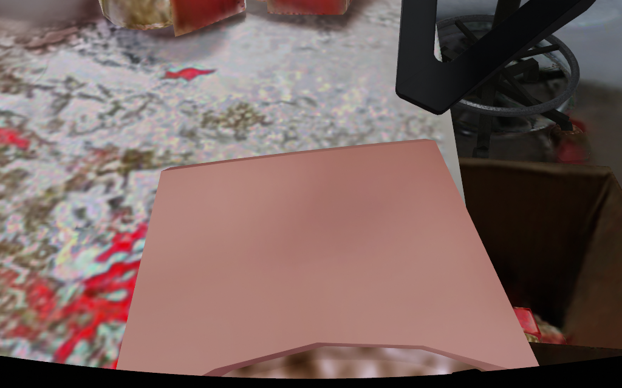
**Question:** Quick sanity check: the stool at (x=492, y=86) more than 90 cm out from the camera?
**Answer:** yes

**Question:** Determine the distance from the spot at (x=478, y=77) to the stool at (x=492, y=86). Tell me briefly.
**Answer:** approx 134.5 cm

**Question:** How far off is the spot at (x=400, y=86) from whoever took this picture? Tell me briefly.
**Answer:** 19.0 cm, roughly.

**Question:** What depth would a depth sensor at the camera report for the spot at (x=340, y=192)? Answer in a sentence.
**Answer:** I'd estimate 13.2 cm.

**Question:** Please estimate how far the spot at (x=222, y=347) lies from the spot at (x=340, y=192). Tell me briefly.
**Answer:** Looks like 3.7 cm.

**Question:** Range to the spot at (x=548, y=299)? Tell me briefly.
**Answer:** 108.2 cm.

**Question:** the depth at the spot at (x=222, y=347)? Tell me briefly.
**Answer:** 11.7 cm from the camera.

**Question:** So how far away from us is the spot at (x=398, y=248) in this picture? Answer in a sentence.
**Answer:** The spot at (x=398, y=248) sits about 12.5 cm away.

